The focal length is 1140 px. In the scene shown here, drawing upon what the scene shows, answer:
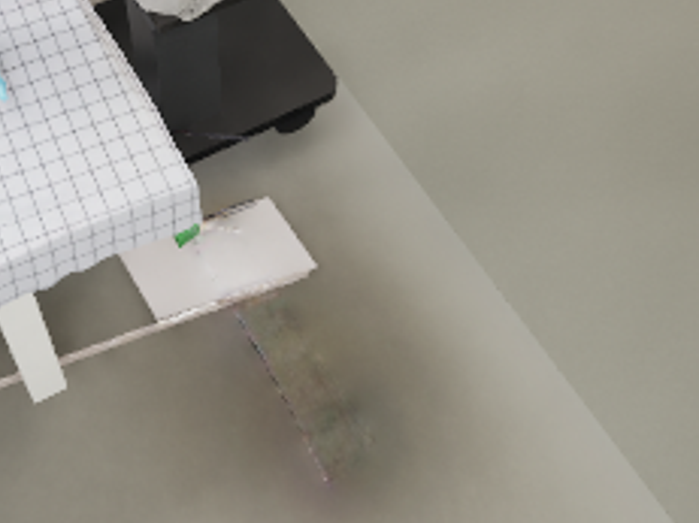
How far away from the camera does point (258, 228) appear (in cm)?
278.1

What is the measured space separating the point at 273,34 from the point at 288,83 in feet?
0.54

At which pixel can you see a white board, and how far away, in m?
[264,258], 2.742 m

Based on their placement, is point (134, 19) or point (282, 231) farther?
point (282, 231)

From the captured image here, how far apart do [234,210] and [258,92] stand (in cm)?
30.3

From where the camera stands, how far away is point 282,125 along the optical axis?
9.463 ft

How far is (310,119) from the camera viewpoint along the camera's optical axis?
9.623ft

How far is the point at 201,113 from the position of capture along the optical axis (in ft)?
8.23

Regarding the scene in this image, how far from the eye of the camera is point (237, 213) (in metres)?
2.80

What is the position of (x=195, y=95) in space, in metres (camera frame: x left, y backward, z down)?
(0.334, -2.440, -0.360)

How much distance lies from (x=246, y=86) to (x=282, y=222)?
358mm

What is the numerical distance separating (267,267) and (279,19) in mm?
682

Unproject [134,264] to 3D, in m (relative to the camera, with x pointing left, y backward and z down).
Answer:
(0.514, -2.712, 0.009)

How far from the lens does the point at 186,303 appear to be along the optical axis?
2.67 meters

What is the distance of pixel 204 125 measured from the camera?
9.072 feet

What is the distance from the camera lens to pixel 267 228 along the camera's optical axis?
9.131ft
